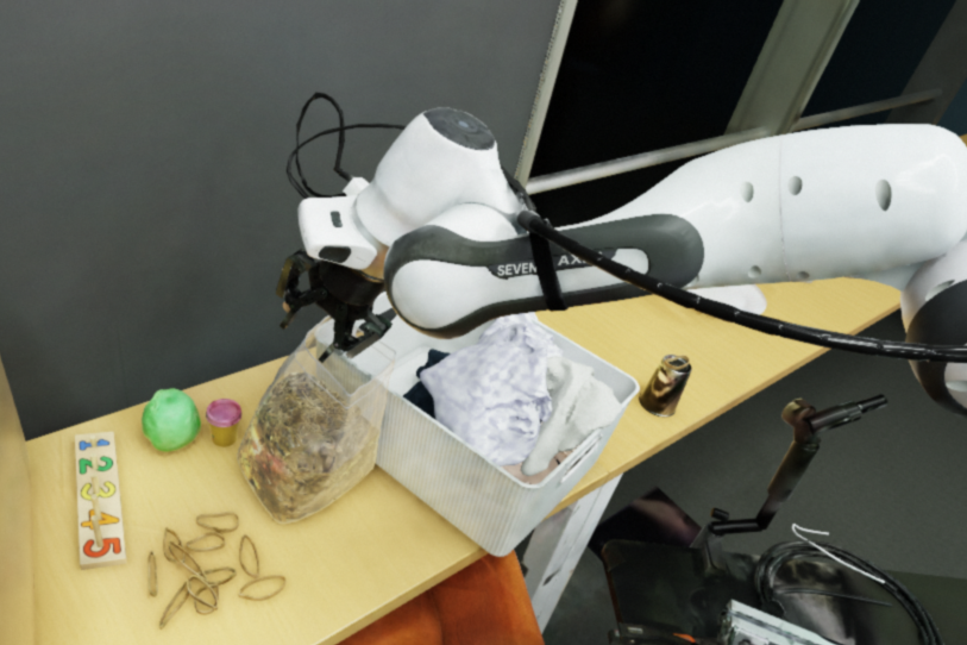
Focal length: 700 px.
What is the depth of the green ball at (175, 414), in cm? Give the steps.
Physical span ≈ 7.8 cm
Edges: (150, 440), (192, 398)
Span in the image = √((192 - 150)² + (440 - 398)²) = 59 px
Depth = focal length · physical span / span in the image = 700 · 7.8 / 59 = 92.5 cm
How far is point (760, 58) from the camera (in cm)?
187.3
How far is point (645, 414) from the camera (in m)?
1.18
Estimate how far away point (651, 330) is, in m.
1.38
